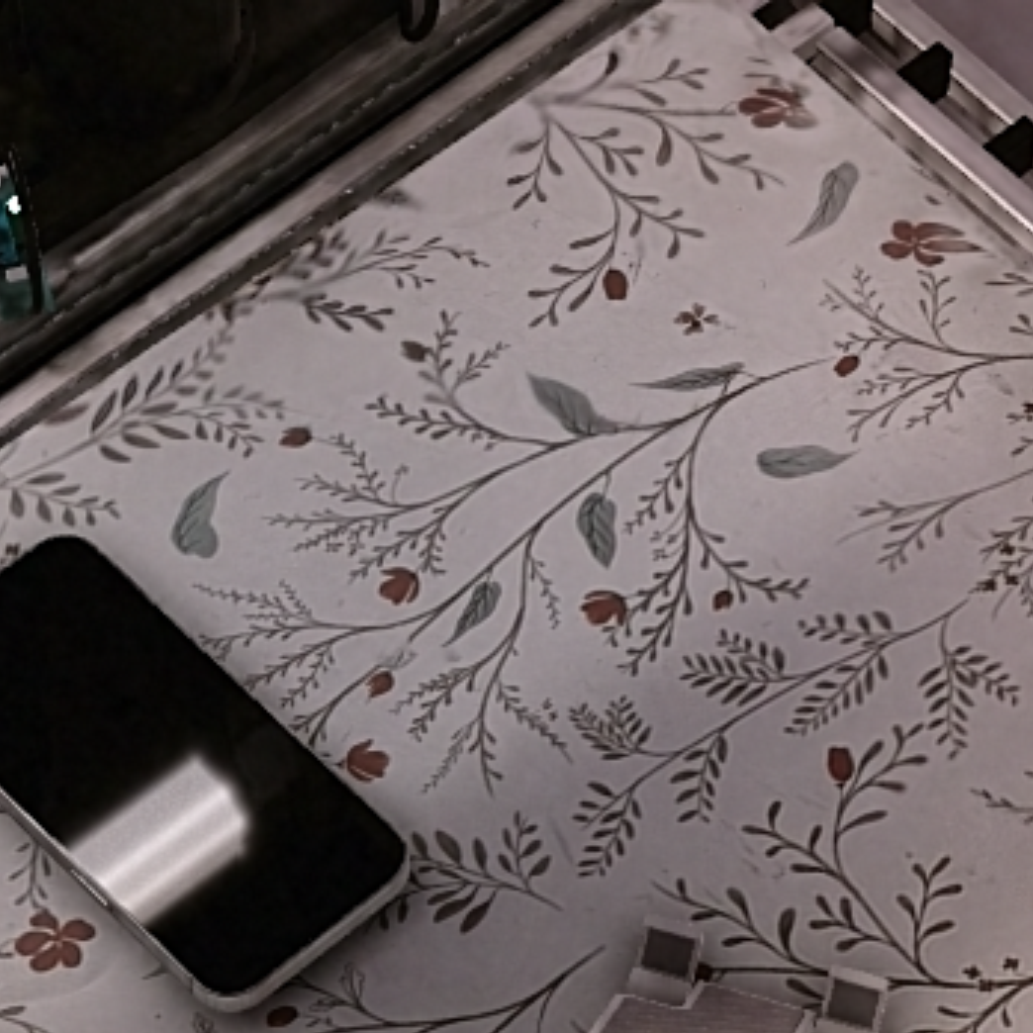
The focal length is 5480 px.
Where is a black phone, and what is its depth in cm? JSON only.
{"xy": [114, 749], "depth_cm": 146.2}
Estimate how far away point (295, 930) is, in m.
1.433
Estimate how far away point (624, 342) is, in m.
1.550
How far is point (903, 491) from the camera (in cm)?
152.6
